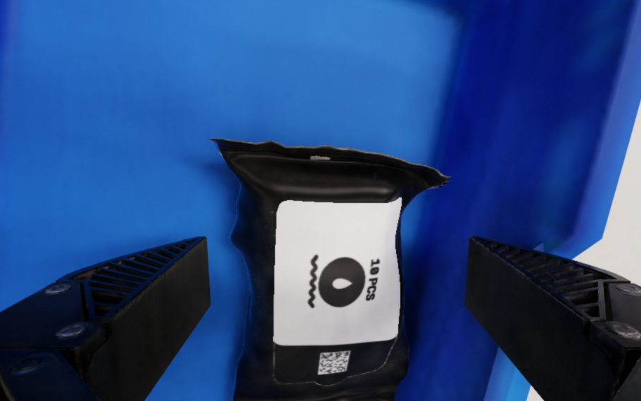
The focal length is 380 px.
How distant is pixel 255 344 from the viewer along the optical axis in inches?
6.60

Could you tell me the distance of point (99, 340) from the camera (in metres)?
0.073

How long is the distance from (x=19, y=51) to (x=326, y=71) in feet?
0.408

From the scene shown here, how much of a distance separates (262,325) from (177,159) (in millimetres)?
81

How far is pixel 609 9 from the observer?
115 mm

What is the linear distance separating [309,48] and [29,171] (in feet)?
0.428

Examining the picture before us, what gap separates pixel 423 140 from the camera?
0.185 metres

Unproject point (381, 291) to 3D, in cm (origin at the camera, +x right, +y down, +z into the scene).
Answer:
(2.5, 3.7, 15.4)

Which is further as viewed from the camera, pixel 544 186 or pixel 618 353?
pixel 544 186

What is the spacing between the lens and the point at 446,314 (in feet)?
0.541

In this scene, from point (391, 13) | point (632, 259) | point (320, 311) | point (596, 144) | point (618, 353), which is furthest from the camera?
point (632, 259)

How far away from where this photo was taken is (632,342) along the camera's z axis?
66mm

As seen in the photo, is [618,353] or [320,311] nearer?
[618,353]

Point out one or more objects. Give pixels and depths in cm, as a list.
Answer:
- black packet [331,295]: 14.9 cm

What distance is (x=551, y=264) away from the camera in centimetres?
10.6

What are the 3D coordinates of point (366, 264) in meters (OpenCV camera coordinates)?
(0.018, 0.024, 0.145)

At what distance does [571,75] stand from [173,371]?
20.8 centimetres

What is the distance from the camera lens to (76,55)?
159mm
